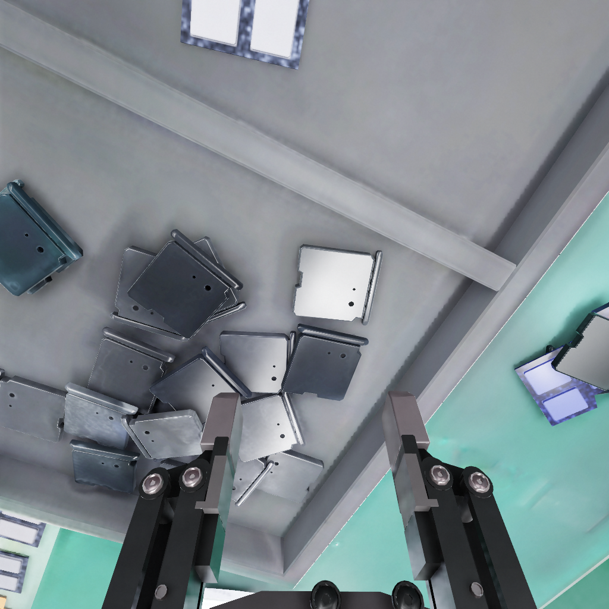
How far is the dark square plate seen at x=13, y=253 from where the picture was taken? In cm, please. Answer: About 16.5 cm from the camera.
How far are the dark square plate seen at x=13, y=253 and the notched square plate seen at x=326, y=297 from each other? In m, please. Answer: Around 0.150 m.
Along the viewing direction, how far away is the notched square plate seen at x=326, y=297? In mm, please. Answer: Roughly 180 mm.
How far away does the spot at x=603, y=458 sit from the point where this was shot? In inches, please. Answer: It's roughly 9.6 in from the lens.
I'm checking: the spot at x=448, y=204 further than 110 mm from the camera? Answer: yes
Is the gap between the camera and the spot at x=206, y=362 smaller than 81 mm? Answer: no
